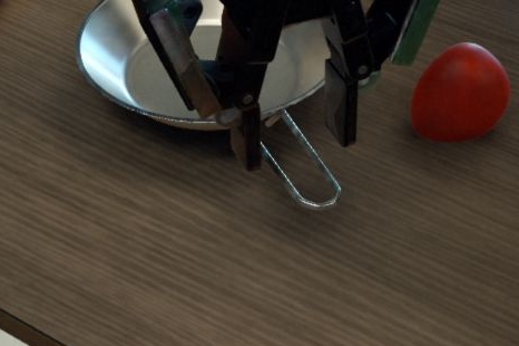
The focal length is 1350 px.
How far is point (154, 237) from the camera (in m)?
0.608
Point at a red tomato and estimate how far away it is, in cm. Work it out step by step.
Pixel: (446, 101)
Edge pixels: (420, 136), (497, 59)
Size in pixels = sqrt((497 - 420)^2 + (136 - 59)^2) = 109 px
Real size: about 5.1 cm
Distance = focal length * real size / size in pixels = 1350 * 5.1 / 109 = 63.2 cm
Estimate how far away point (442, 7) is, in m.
0.737
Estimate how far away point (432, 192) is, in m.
0.622
